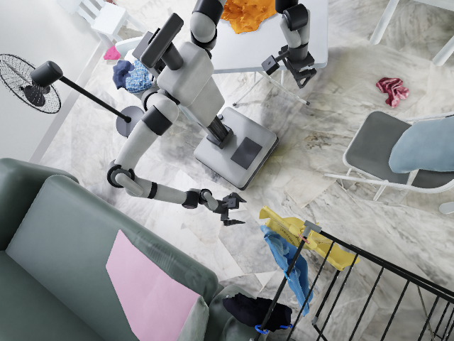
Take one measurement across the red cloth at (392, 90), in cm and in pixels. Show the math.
Actual span: about 20.1 cm
Edges: (383, 77), (399, 99)
Span in pixels = sqrt((399 - 383)^2 + (99 - 77)^2) = 27 px
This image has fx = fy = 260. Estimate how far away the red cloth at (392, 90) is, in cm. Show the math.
Depth = focal length * actual span / span in pixels = 260 * 20.1 / 27 = 193.6 cm
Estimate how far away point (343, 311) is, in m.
1.674
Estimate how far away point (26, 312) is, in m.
1.455
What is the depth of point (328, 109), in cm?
195.2
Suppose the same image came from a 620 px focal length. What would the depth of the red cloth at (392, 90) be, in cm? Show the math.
Depth = focal length * actual span / span in pixels = 620 * 20.1 / 27 = 461.6 cm
